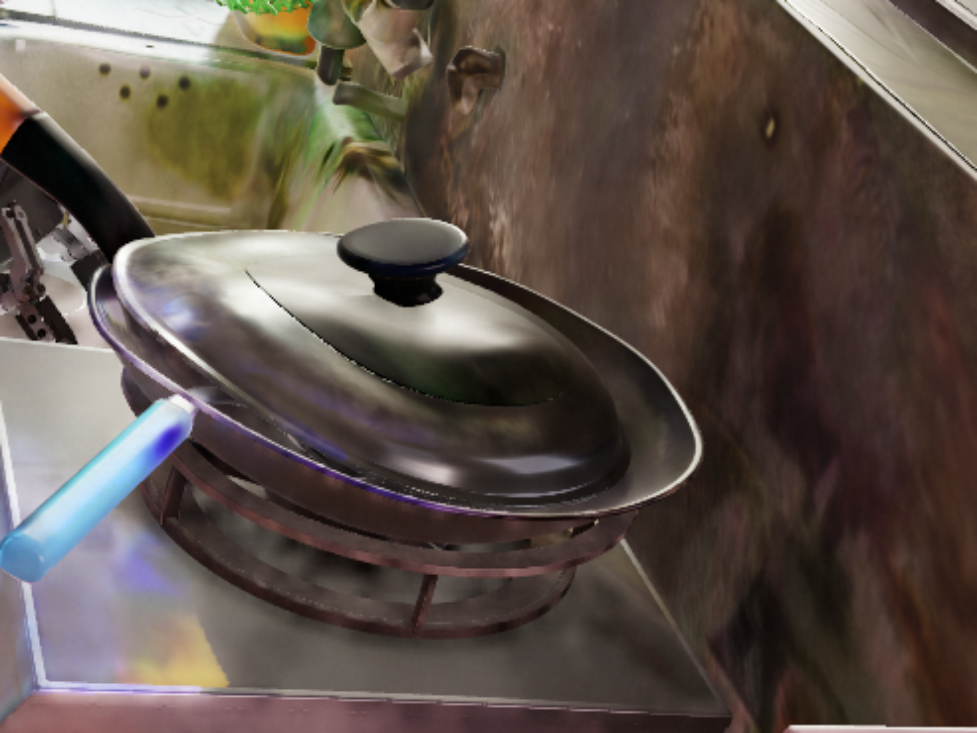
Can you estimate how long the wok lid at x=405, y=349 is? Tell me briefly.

around 24.0 cm

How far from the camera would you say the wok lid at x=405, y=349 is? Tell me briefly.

Estimated at 95.6 cm.

